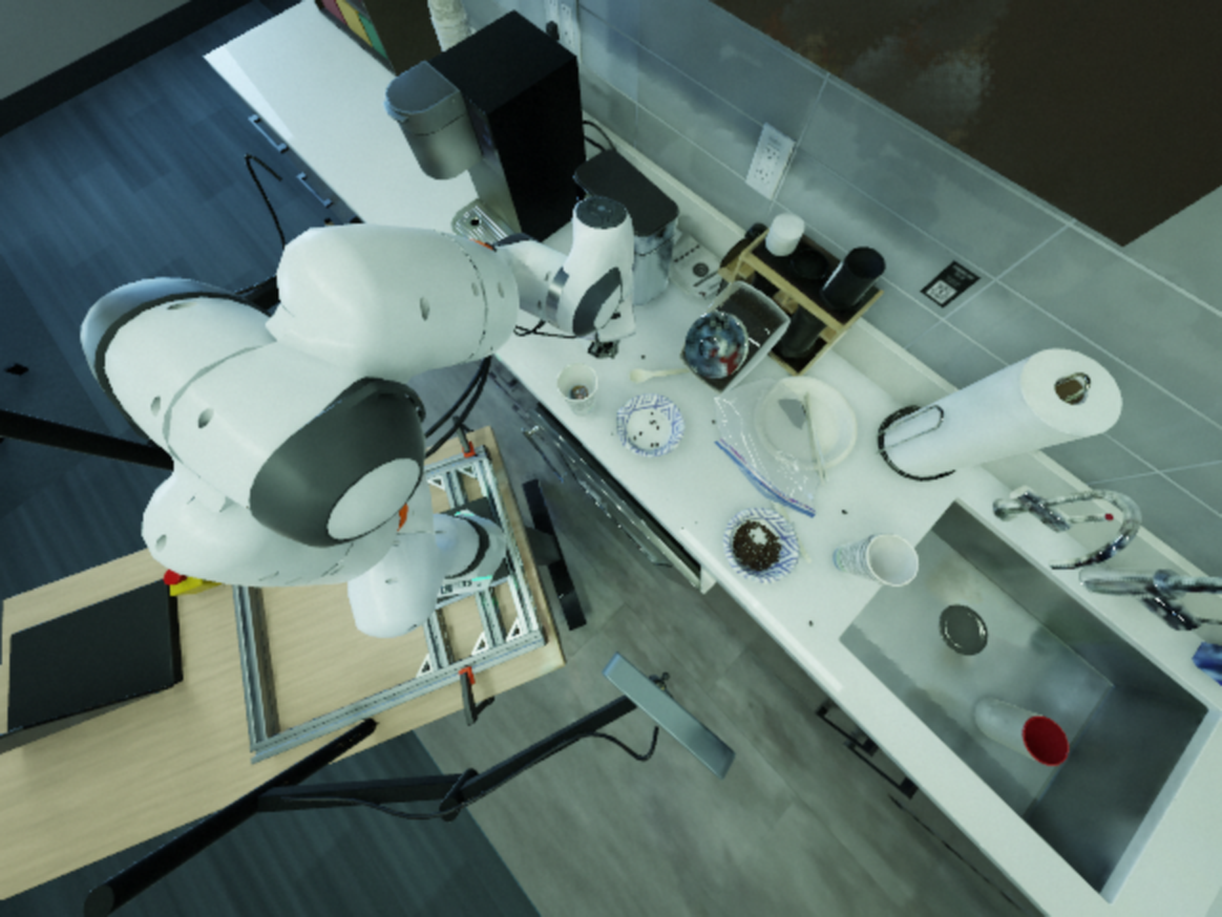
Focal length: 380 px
Question: Which has more distance from the camera: the coffee machine at (461, 102) or the paper towel roll at (1035, 417)?
Answer: the coffee machine

Question: Looking at this picture, how long is the clear zip bag at (783, 463)? Say it as you would aloud.
Answer: twenty-seven centimetres

Question: How much is the width of the clear zip bag at (783, 463)? Say it as you would aloud.
Answer: seventeen centimetres

Question: Find the distance between the clear zip bag at (783, 463) and the camera. Say it as you would aloud.
Answer: eighty centimetres

